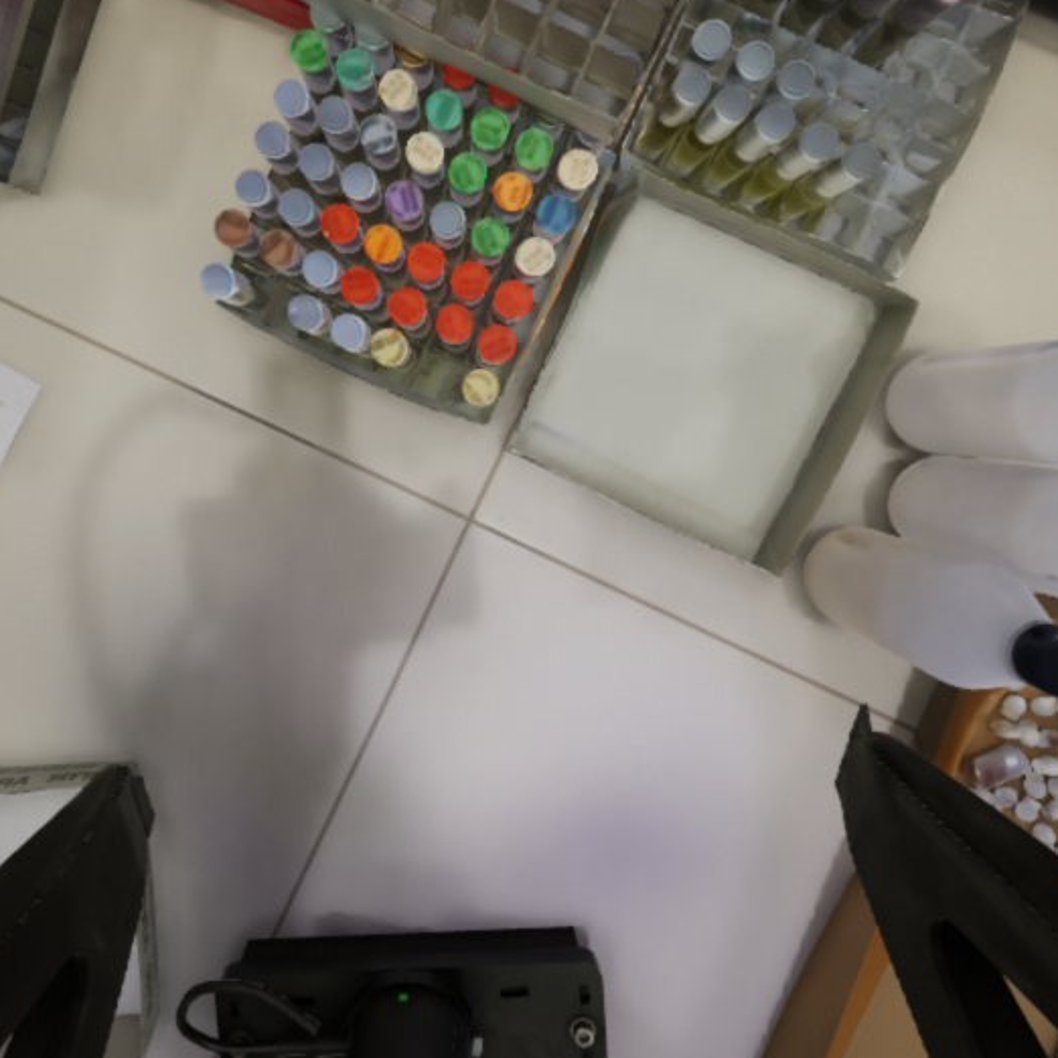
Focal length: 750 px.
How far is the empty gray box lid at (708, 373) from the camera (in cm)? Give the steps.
Physical size: about 15.7 cm
Edge pixels: (643, 516), (775, 229)
Apparent size = sqrt((775 - 643)^2 + (516 - 229)^2) = 316 px
Depth = focal length * physical size / apparent size = 750 * 15.7 / 316 = 37.3 cm
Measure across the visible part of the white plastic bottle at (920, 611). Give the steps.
Physical size: about 4.9 cm
Edge pixels: (900, 658), (947, 551)
Apparent size = sqrt((947 - 900)^2 + (658 - 551)^2) = 117 px
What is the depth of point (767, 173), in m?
0.346
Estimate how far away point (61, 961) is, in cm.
7.6
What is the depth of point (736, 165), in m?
0.345
